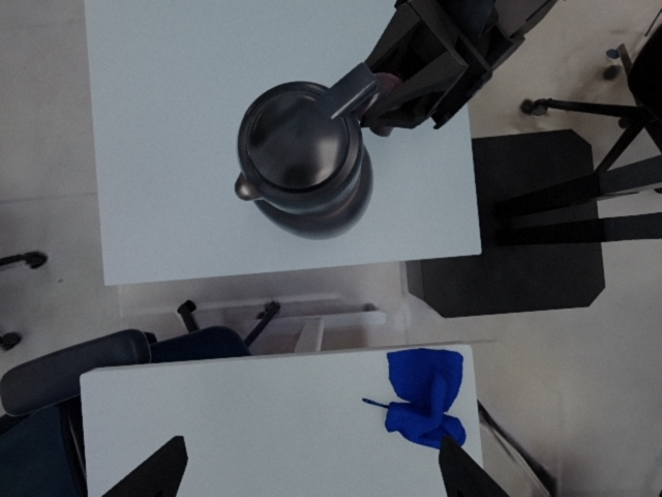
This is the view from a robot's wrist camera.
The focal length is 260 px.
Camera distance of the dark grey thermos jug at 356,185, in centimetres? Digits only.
23.2
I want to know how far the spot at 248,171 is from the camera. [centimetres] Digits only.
18.8
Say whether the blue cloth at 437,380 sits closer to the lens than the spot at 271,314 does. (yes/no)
Yes
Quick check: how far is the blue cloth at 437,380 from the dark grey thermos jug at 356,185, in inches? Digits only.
11.3
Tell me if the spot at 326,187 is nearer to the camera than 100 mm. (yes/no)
No
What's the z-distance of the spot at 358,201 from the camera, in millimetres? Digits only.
235
